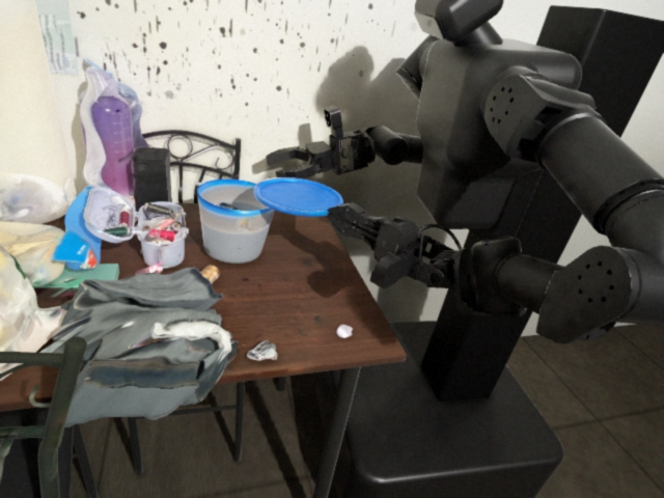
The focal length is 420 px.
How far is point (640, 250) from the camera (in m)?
0.422
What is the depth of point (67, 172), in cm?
98.3
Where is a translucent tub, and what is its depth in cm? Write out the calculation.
Pixel: (215, 221)
Edge pixels: (201, 221), (270, 221)
Apparent size = 270 - 201 = 69 px
True size: about 14.8 cm
Distance from the camera = focal length * true size / apparent size = 420 * 14.8 / 69 = 90.1 cm
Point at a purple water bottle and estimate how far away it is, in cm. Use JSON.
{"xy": [110, 156], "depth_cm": 97.3}
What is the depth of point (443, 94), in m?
0.795
